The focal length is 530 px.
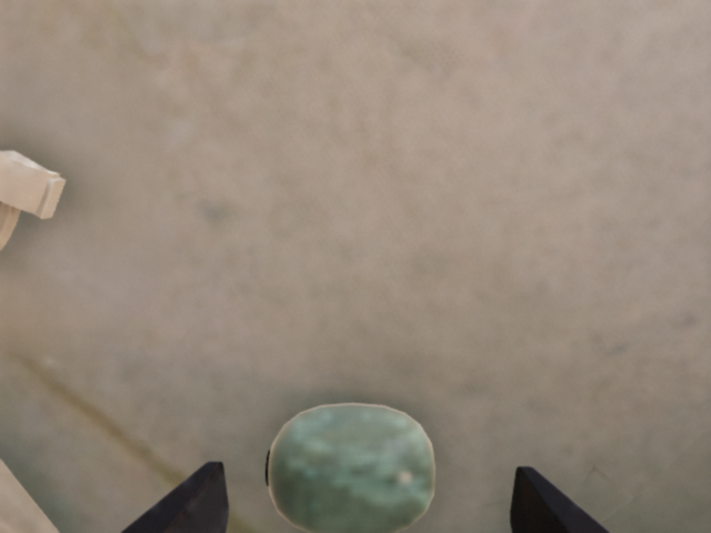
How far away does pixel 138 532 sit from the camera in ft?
0.248

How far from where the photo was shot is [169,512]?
8.1 centimetres

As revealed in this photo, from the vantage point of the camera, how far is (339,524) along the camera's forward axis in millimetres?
103

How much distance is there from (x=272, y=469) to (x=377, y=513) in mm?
23

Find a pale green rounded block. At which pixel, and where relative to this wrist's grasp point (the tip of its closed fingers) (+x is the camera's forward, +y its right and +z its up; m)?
[323,452], offset (-0.002, -0.009, 0.008)

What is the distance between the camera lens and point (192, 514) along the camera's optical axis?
0.086 metres

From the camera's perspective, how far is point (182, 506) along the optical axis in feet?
0.273

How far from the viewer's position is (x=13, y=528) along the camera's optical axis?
0.117 meters

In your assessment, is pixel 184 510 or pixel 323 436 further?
pixel 323 436

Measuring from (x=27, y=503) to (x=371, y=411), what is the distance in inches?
3.26

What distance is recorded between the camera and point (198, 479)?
94 mm

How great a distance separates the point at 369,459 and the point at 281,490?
1.9 centimetres

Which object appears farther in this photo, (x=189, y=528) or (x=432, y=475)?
(x=432, y=475)

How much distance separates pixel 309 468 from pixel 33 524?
0.070m

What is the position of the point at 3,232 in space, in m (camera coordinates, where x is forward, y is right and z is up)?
(0.109, -0.073, 0.007)

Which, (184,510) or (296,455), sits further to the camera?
(296,455)

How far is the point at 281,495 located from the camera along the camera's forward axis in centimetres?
10.5

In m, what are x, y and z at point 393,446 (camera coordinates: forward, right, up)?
(0.104, 0.008, -0.036)
